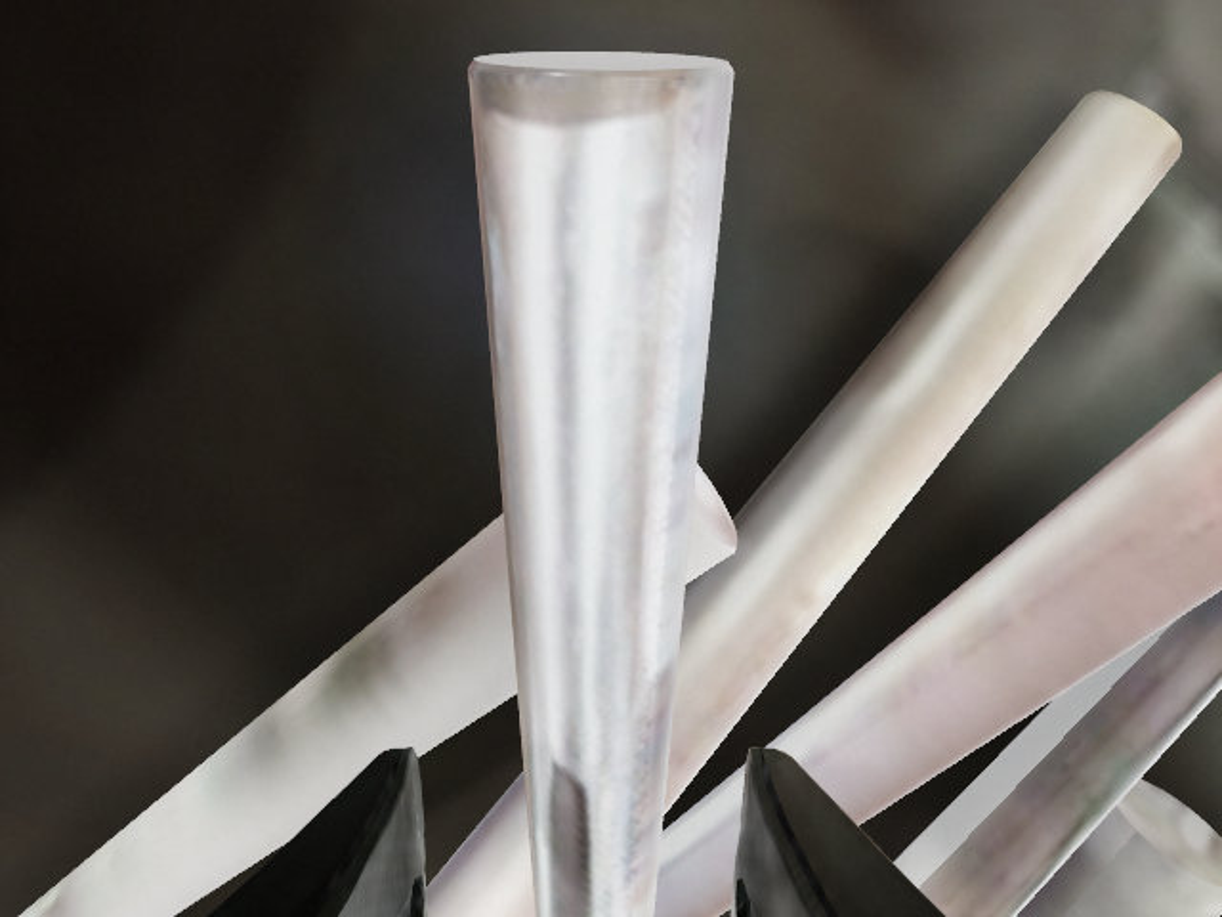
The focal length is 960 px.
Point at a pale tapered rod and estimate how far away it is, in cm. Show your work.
Position in the image: (732, 608)
Opposite edges: (830, 402), (927, 478)
Size in pixels = √((927 − 830)² + (478 − 402)²) = 123 px
Physical size ≈ 1.6 cm
Distance from the camera = focal length × physical size / size in pixels = 960 × 1.6 / 123 = 12.5 cm
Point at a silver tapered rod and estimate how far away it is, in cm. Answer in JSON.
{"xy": [611, 400], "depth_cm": 8.8}
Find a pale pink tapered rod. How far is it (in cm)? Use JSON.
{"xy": [1142, 583], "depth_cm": 12.5}
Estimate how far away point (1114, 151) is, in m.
0.11
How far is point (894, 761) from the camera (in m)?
0.14
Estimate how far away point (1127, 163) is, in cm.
11.2
